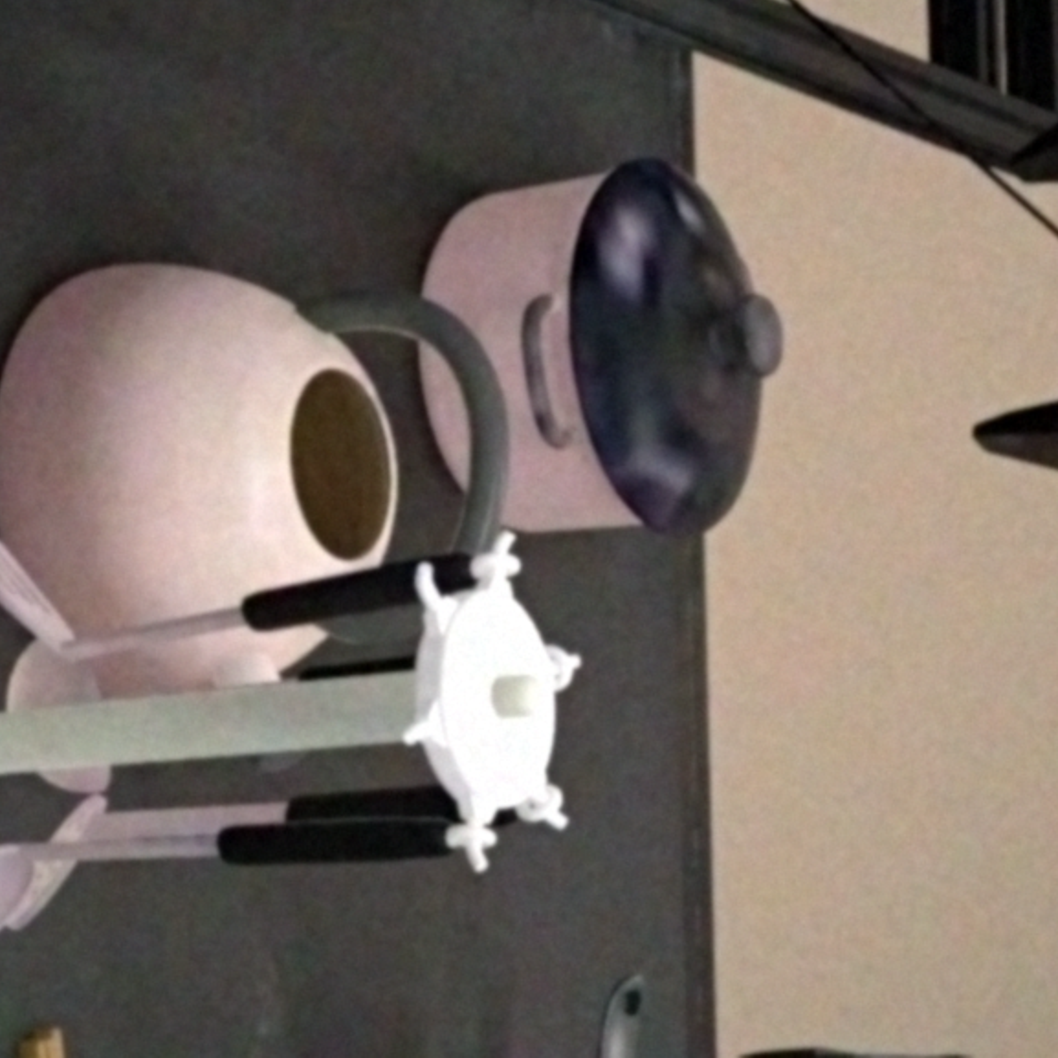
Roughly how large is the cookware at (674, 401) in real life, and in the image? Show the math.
Physical span ~ 11.2 cm
Opposite edges: (674, 165), (674, 536)
Span in pixels = 536 - 165 = 371 px
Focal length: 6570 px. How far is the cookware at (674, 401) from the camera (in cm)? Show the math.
Depth = focal length * physical span / span in pixels = 6570 * 11.2 / 371 = 198.3 cm
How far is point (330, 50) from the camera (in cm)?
192.5
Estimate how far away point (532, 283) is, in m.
1.927
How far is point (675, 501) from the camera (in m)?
1.941
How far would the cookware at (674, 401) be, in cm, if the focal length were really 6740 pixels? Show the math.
Depth = focal length * physical span / span in pixels = 6740 * 11.2 / 371 = 203.5 cm
